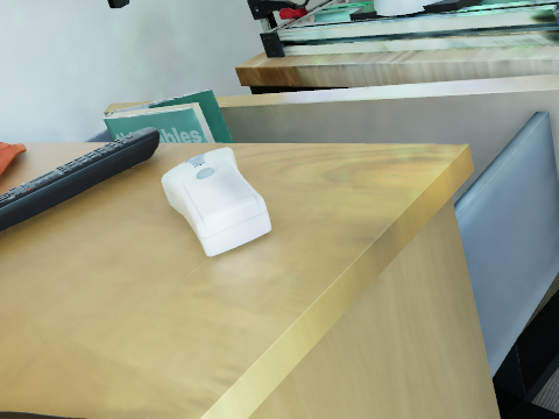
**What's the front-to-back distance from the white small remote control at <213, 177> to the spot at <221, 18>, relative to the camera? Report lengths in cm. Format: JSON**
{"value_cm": 96.9}

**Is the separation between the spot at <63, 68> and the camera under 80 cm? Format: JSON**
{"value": false}

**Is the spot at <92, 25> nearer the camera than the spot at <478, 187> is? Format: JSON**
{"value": false}

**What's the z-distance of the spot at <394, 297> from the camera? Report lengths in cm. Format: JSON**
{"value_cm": 41.9}

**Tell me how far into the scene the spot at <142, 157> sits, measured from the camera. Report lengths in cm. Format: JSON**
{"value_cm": 64.0}

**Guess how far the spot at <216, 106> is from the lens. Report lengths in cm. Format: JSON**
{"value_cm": 83.3}

